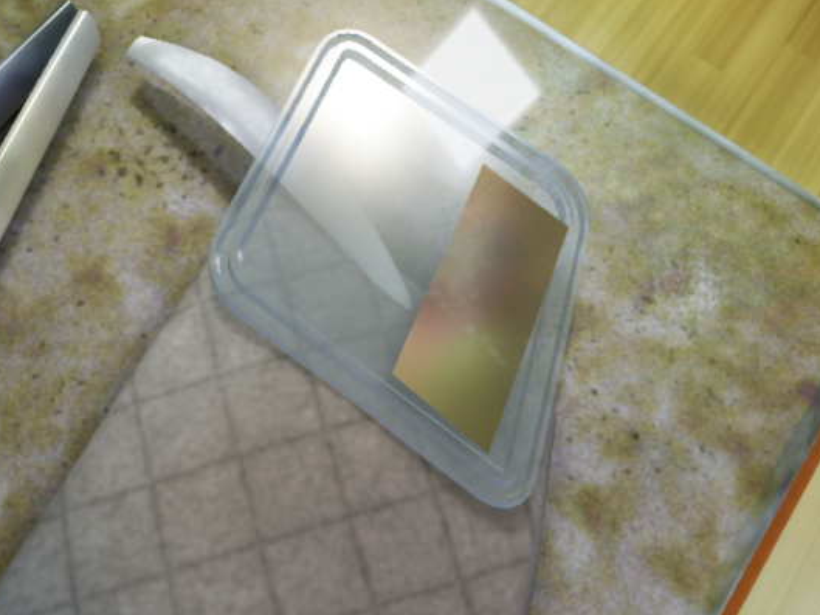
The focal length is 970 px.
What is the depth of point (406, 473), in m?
0.330
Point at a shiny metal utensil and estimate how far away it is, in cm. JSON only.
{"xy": [2, 92], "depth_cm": 37.5}
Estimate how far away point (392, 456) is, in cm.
33.1
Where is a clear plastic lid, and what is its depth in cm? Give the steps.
Pixel: (445, 271)
Edge pixels: (257, 153), (562, 360)
Size in pixels = sqrt((562 - 257)**2 + (360 - 153)**2) = 369 px
Actual size ~ 13.6 cm
Distance = focal length * actual size / size in pixels = 970 * 13.6 / 369 = 35.8 cm
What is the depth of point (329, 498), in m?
0.322
